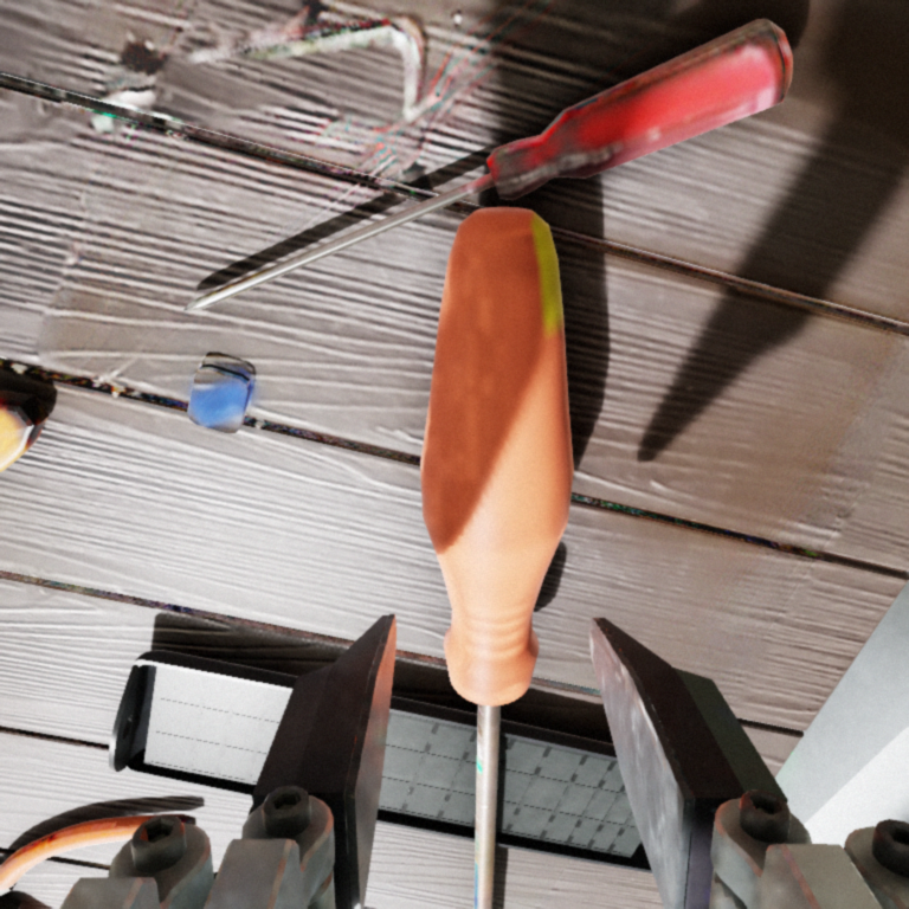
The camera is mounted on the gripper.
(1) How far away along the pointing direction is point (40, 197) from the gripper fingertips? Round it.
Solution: The gripper's remaining advance to be level with point (40, 197) is 1 centimeter.
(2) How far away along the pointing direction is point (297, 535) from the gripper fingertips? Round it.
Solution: The gripper's remaining advance to be level with point (297, 535) is 3 centimeters.
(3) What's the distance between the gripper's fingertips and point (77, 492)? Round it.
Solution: The distance separating point (77, 492) from the fingertips is 10 centimeters.
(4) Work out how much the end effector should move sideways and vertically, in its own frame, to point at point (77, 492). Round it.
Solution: The sideways and vertical offset from the gripper's axis to point (77, 492) is 10 centimeters left and 2 centimeters up.
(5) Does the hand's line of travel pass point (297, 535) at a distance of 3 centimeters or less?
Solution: No
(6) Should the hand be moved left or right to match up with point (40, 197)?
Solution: To grasp point (40, 197), the jaws have to slide left.
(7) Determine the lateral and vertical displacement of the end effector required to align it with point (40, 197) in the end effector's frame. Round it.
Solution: The alignment correction needed for point (40, 197) in the gripper's own frame is 9 centimeters left and 8 centimeters up.
